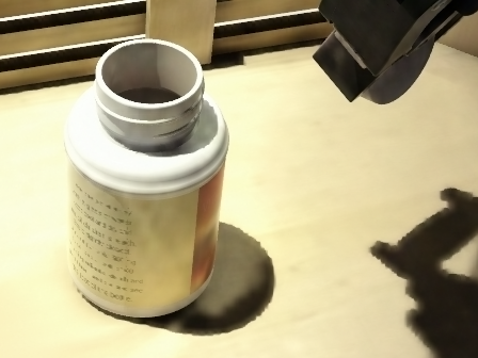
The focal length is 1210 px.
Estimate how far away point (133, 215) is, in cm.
40.2
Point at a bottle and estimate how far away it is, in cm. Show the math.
Position in the image: (136, 200)
Edge pixels: (146, 39), (146, 317)
Span in pixels = 317 - 39 = 278 px
Actual span ≈ 10.0 cm
Distance = focal length × actual span / span in pixels = 1210 × 10.0 / 278 = 43.5 cm
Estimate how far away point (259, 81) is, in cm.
54.0
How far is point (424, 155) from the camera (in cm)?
51.2
